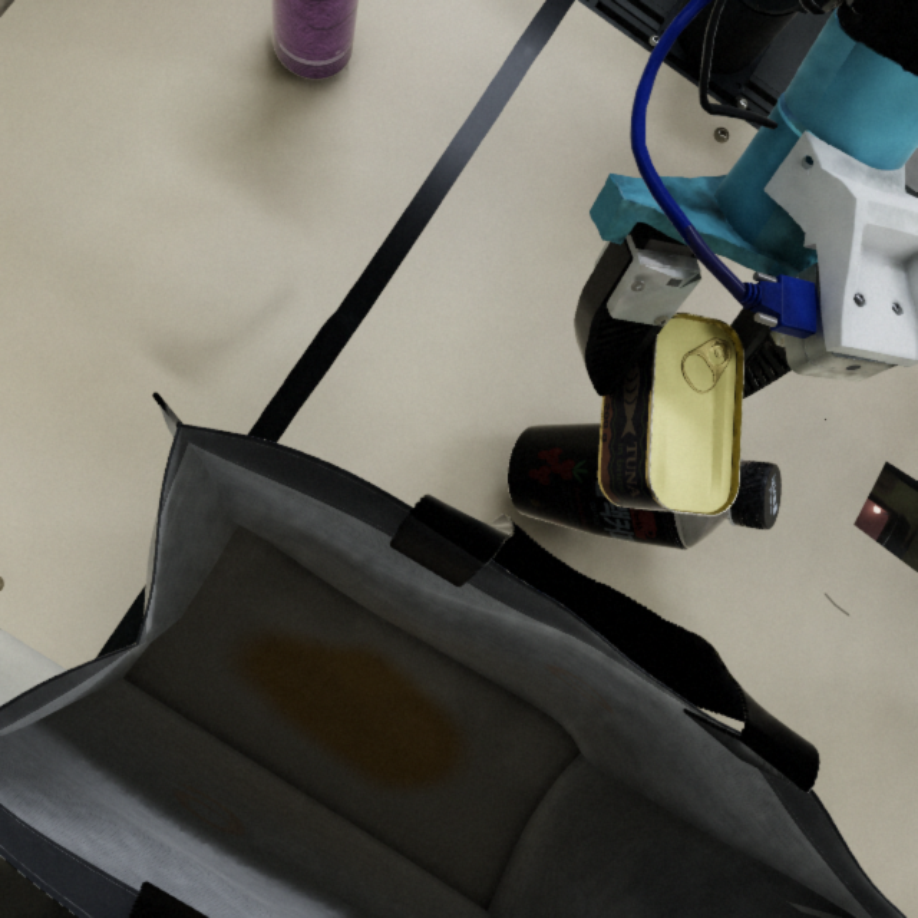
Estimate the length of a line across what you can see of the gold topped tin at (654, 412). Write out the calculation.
Real size ≈ 7.2 cm
Opposite edges: (601, 410), (742, 416)
Apparent size = √((742 - 601)² + (416 - 410)²) = 141 px
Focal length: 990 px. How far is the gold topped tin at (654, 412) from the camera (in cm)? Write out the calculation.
Distance from the camera = focal length × real size / apparent size = 990 × 7.2 / 141 = 50.6 cm
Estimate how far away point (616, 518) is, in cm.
61.5
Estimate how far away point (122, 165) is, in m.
0.674
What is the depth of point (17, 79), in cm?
66.9
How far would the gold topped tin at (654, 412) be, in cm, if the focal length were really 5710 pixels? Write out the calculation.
Distance from the camera = focal length × real size / apparent size = 5710 × 7.2 / 141 = 291.6 cm
